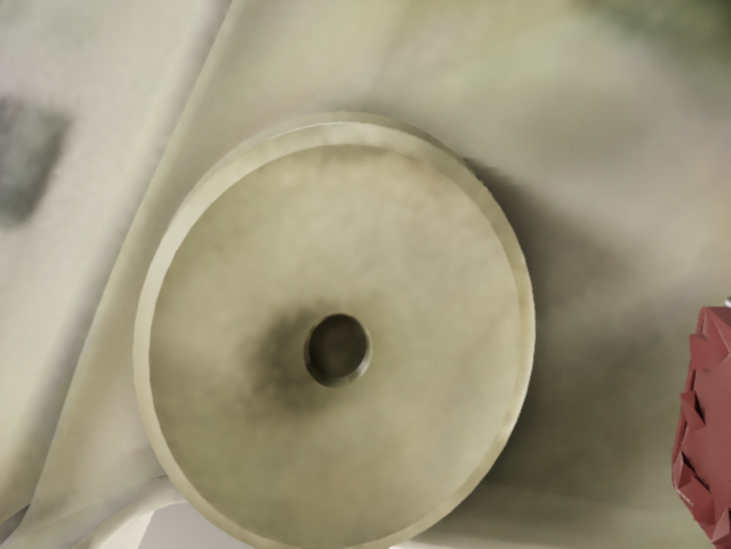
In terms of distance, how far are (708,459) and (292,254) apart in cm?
4.1

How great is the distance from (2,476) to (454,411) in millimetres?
64

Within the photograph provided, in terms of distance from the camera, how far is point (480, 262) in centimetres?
8.8

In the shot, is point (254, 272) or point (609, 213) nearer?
point (254, 272)

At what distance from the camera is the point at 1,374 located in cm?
11.4

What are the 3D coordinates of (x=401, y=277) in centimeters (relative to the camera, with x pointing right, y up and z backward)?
(0.4, 0.0, -8.7)

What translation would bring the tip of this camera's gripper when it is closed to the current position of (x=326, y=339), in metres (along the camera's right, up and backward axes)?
(0.000, 0.003, -0.017)

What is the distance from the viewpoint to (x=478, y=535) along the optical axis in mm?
122

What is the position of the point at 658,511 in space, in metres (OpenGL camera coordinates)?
(0.040, -0.032, -0.120)

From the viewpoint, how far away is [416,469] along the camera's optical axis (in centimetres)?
8.9

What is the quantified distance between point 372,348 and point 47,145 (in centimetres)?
5.4

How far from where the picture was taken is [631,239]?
0.115 meters

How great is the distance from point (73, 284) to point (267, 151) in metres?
0.041

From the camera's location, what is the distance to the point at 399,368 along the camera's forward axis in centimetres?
8.8

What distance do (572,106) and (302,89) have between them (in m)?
0.035

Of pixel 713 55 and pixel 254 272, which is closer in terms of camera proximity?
pixel 254 272

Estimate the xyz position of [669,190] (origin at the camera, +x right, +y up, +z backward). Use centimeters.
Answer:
(3.9, 1.1, -11.4)

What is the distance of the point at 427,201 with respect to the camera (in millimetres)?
87

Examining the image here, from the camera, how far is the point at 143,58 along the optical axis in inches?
4.37

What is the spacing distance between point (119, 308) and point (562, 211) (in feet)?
0.193

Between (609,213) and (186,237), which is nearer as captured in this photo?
(186,237)

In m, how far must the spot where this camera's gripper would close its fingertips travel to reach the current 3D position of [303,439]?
0.017

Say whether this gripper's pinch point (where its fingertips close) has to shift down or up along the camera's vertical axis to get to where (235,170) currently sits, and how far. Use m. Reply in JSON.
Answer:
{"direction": "up", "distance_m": 0.020}

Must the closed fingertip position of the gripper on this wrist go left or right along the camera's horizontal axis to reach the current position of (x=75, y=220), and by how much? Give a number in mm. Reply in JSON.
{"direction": "left", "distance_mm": 33}

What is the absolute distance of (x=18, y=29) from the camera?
112 millimetres
